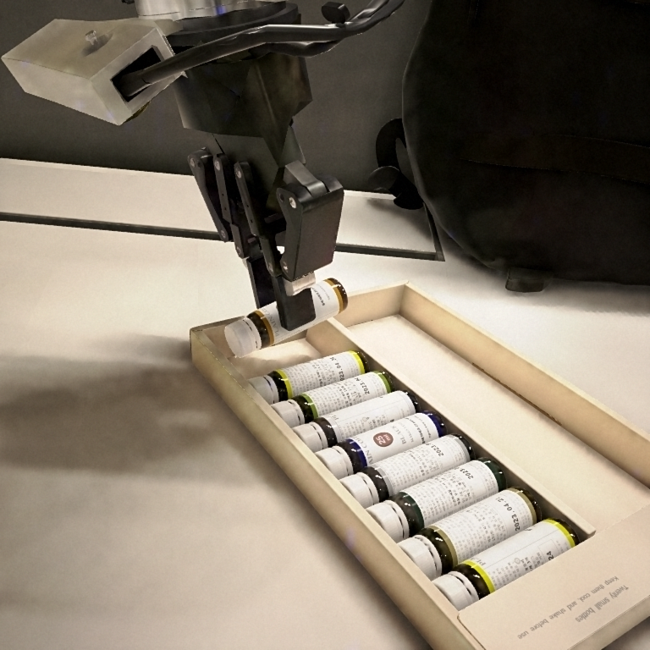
Prompt: Depth of the spot at pixel (x=633, y=465) from the viewer? A rough figure will do.
Response: approx. 42 cm

Prompt: distance camera the spot at pixel (x=28, y=516)
A rough figure will do.
Response: approx. 36 cm

Prompt: For this image, determine the depth of the spot at pixel (x=371, y=619). A rough figure will do.
Response: approx. 32 cm

Prompt: Roughly how far is the spot at pixel (x=28, y=516) from the spot at pixel (x=633, y=465) in the actual scene? A rough figure will do.
Response: approx. 32 cm

Prompt: Checking: how far is the spot at pixel (x=176, y=119) from my camera right now? A rough figure will do.
Response: approx. 80 cm

Prompt: Estimate the distance between the camera and the spot at pixel (x=236, y=186). A rough figure will do.
Response: approx. 42 cm

Prompt: Find the distance between the spot at pixel (x=423, y=273) and the camera. A rough figure will do.
Response: approx. 64 cm

